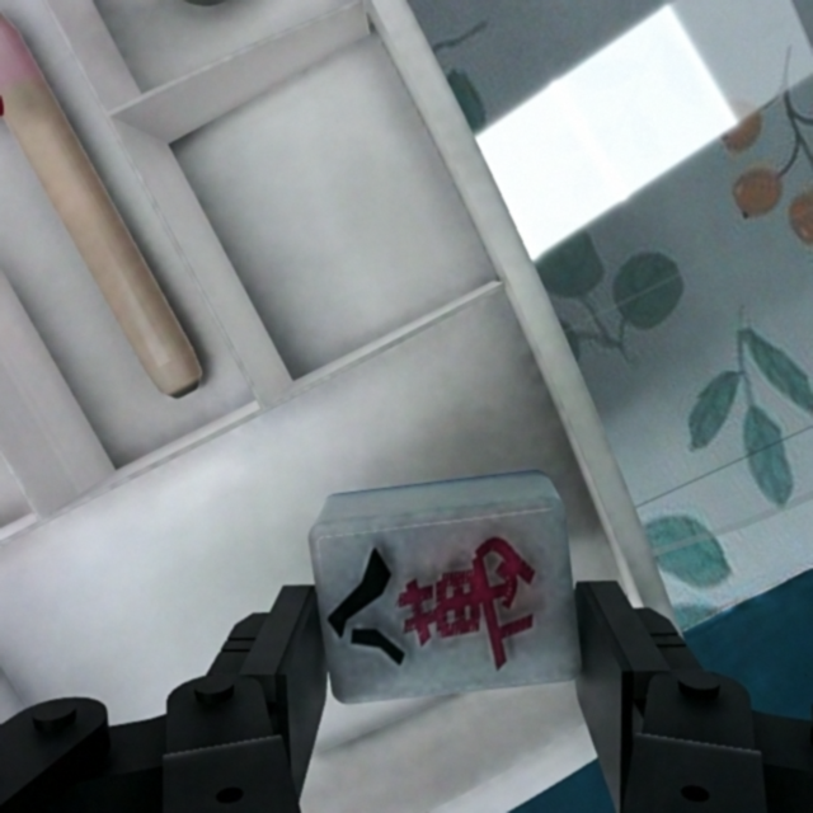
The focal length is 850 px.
From the tips of the fingers, how far is it to the white compartmented container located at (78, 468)? Give it in mm. Return JSON. Answer: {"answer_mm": 88}
From the wrist camera view, how far is the beige rod from the fingertips? Give it in mm. Return JSON. Answer: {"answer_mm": 106}
